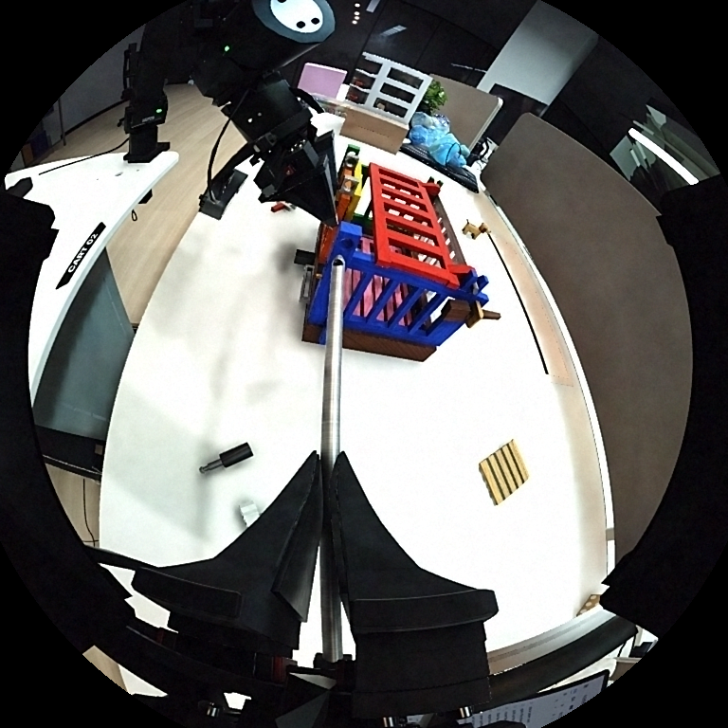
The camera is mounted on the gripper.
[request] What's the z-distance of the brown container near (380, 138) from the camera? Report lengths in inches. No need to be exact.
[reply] About 23 in from the camera.
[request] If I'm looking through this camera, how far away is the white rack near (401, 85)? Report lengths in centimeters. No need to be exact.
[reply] It's 48 cm away.
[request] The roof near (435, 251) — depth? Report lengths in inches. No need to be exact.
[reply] 8 in or so.
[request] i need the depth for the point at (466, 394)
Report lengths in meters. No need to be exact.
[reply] 0.32 m from the camera.
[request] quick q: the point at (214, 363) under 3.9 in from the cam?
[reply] no
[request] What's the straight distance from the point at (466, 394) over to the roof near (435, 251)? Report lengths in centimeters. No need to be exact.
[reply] Just about 18 cm.
